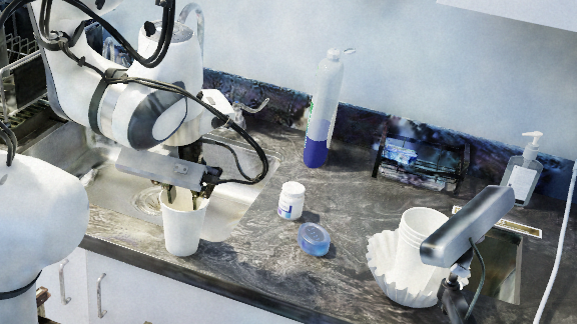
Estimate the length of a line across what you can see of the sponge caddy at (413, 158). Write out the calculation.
Actual size ≈ 19.3 cm
Endpoints: (377, 151), (466, 170)
Size in the image = √((466 - 377)² + (170 - 151)²) = 91 px
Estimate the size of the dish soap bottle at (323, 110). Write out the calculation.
Actual size ≈ 24.4 cm
Endpoints: (313, 168), (332, 60)
Size in the image = √((332 - 313)² + (168 - 60)²) = 110 px
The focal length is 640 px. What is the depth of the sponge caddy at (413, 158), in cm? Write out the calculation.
Depth = focal length × actual size / size in the image = 640 × 19.3 / 91 = 135.7 cm
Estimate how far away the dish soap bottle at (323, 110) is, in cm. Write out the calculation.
Depth = focal length × actual size / size in the image = 640 × 24.4 / 110 = 142.0 cm
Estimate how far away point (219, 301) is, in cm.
115.1
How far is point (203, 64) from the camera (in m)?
1.628
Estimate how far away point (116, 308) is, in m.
1.261
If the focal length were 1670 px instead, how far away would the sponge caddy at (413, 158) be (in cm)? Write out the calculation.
Depth = focal length × actual size / size in the image = 1670 × 19.3 / 91 = 354.2 cm
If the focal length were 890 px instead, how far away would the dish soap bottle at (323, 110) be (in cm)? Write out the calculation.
Depth = focal length × actual size / size in the image = 890 × 24.4 / 110 = 197.4 cm
